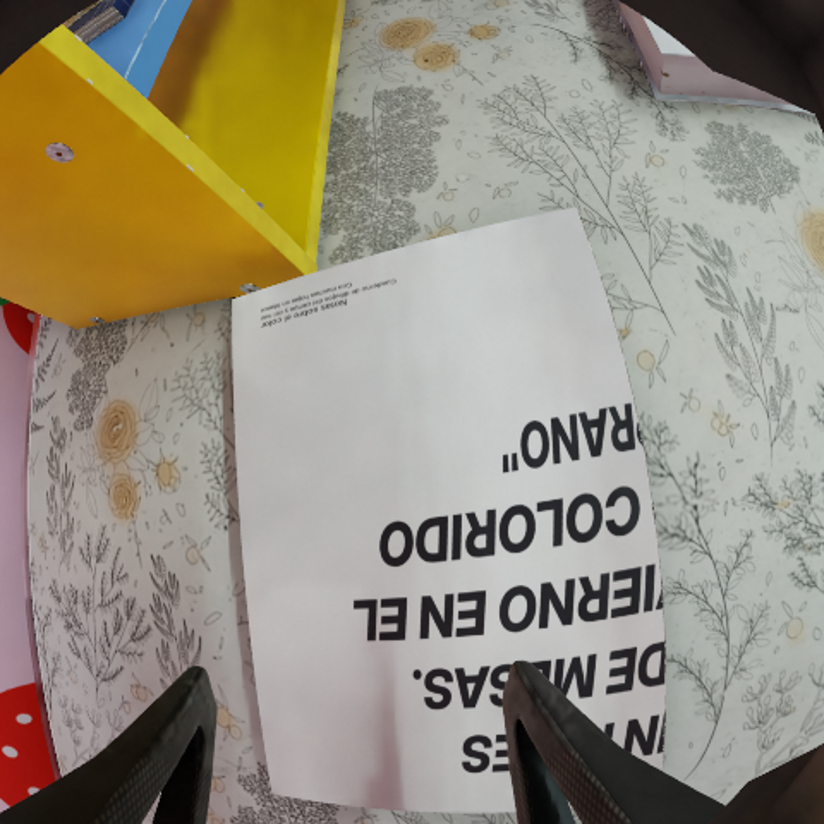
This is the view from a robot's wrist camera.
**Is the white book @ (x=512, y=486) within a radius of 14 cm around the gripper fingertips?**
yes

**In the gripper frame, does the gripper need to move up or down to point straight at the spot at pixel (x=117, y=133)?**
up

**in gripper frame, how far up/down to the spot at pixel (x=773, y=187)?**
13.2 cm up

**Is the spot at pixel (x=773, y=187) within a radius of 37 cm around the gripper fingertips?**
yes

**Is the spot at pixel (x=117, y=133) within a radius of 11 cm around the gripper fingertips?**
no

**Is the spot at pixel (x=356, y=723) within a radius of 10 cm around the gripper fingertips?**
yes

